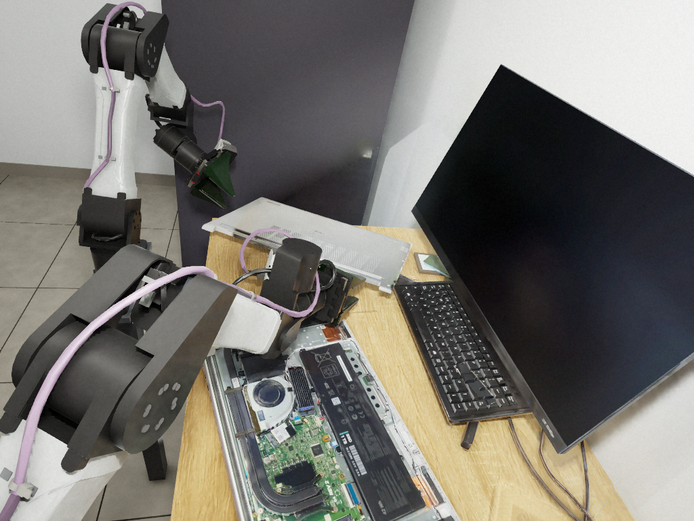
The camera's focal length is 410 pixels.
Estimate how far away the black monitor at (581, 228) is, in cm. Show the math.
True span ~ 33.6 cm
Endpoints: (465, 300), (682, 168)
Span in the image = sqrt((682 - 465)**2 + (300 - 168)**2) = 254 px
Depth = focal length * true span / span in the image = 410 * 33.6 / 254 = 54.2 cm
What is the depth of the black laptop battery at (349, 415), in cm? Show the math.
True span ~ 26.6 cm
Endpoints: (315, 348), (402, 517)
Span in the image = sqrt((402 - 315)**2 + (517 - 348)**2) = 190 px
Depth = focal length * true span / span in the image = 410 * 26.6 / 190 = 57.4 cm
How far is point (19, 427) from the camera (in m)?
0.255
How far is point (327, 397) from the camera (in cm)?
60.7
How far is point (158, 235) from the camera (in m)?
2.052
